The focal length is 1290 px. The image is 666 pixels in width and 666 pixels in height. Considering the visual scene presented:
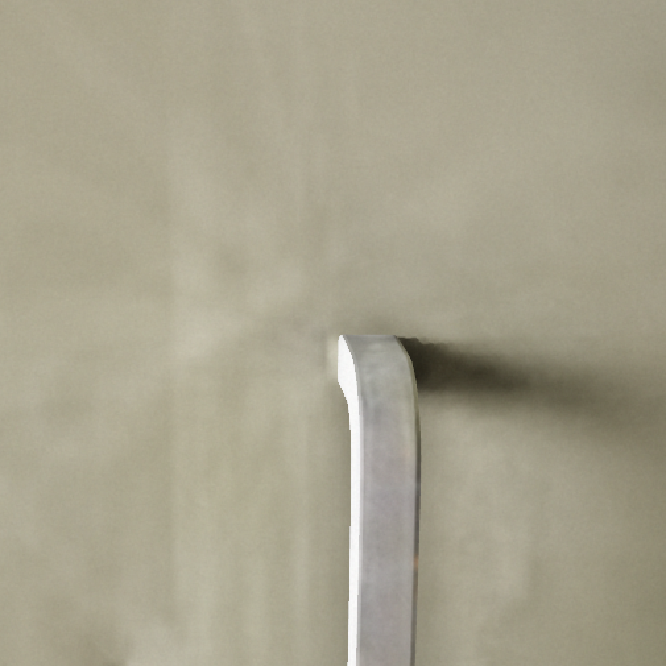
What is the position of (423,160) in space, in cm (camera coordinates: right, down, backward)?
(1.4, -2.7, -20.8)

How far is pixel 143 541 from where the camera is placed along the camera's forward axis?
21.3 centimetres

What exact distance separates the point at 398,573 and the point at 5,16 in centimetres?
10.3

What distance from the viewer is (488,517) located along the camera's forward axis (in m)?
0.218

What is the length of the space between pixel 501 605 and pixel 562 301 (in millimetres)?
53

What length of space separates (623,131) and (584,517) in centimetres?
6.4

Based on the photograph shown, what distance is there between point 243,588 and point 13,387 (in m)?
0.051

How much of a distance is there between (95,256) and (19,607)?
60 mm

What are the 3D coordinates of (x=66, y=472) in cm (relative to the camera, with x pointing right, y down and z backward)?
(-4.4, 2.3, -21.0)

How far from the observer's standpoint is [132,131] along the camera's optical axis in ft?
0.665

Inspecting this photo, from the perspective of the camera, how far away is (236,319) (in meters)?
0.209

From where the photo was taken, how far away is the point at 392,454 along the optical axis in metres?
0.184

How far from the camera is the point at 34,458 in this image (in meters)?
0.209

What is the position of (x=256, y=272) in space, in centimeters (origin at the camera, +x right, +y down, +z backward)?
(-1.2, -1.0, -20.8)

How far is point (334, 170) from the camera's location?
0.678 ft

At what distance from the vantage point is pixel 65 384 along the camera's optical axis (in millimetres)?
208

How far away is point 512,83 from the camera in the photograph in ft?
0.681
